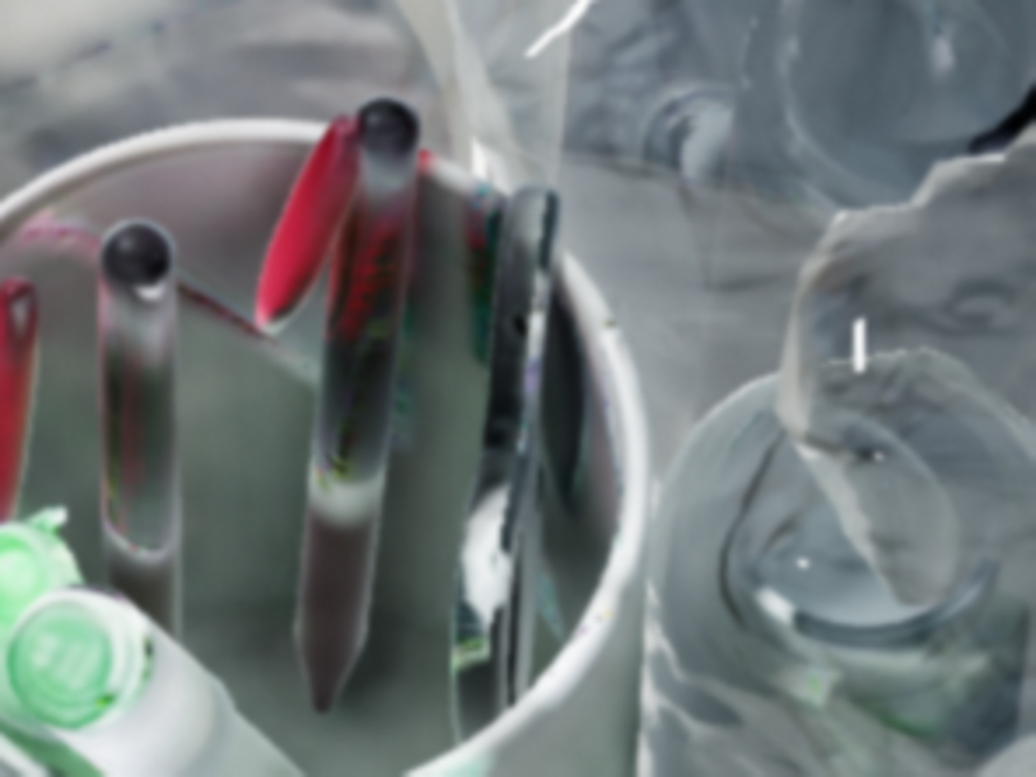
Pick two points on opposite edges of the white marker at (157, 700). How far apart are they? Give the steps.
Real size ≈ 1.4 cm
Opposite edges: (98, 767), (195, 658)
Size in pixels = √((195 - 98)² + (767 - 658)²) = 146 px
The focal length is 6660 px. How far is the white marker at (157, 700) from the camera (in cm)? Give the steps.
Depth = focal length × real size / size in pixels = 6660 × 1.4 / 146 = 63.9 cm
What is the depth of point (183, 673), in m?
0.614
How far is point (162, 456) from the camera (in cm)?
66.3
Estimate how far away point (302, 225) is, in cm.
66.0
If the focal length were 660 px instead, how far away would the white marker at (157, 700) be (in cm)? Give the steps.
Depth = focal length × real size / size in pixels = 660 × 1.4 / 146 = 6.3 cm
